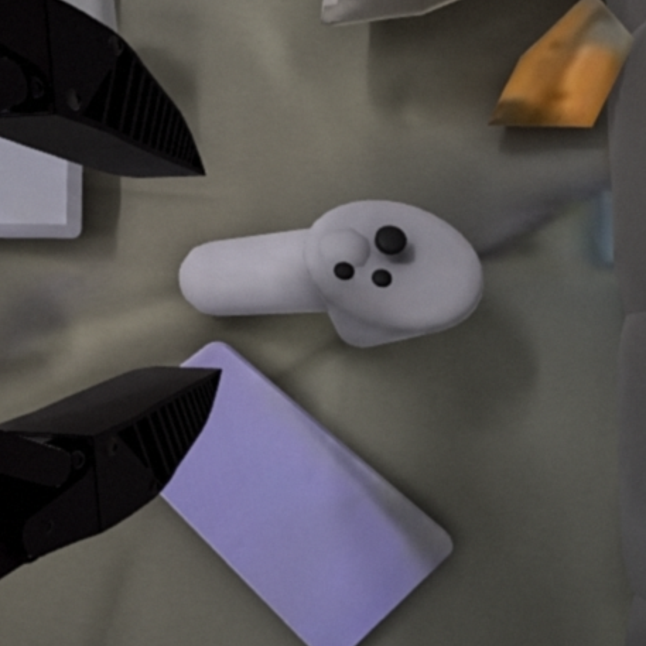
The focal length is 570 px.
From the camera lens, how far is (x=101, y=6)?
0.250m

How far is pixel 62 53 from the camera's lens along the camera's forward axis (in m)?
0.120

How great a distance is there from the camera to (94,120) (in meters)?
0.129

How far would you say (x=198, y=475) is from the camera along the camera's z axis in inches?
10.24

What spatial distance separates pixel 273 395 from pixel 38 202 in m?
0.129

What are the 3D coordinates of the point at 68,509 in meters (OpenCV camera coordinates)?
(-0.050, 0.038, 0.117)

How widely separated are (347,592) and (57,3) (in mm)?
247

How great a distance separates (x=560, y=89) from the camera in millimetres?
293

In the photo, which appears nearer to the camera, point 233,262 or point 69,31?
point 69,31

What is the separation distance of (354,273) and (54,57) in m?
0.129

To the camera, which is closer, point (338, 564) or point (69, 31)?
point (69, 31)

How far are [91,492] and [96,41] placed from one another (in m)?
0.096

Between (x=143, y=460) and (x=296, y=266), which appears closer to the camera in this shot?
(x=143, y=460)

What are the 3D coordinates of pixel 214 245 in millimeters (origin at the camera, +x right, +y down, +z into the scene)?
(-46, -33, 256)

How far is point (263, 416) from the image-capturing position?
0.875ft

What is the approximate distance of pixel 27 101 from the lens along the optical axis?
0.393 ft

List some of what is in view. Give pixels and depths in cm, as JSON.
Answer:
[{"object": "lilac power bank", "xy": [315, 564], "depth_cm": 26.3}, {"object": "orange wrapper", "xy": [563, 78], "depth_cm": 29.3}, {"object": "white hand controller", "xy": [383, 269], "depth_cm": 22.8}]

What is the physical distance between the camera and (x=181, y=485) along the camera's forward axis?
25.9 centimetres
